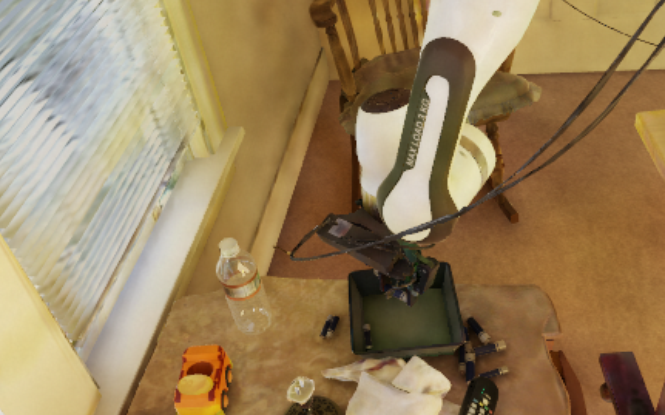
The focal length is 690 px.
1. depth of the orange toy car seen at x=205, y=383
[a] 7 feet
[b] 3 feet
b
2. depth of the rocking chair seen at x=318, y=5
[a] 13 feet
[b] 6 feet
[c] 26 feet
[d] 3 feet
b
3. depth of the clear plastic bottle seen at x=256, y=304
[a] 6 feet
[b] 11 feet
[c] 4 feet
c
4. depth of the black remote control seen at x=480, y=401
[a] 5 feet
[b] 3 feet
b
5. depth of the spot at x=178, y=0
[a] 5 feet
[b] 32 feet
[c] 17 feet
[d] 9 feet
a
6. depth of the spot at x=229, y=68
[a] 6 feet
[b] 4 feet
a
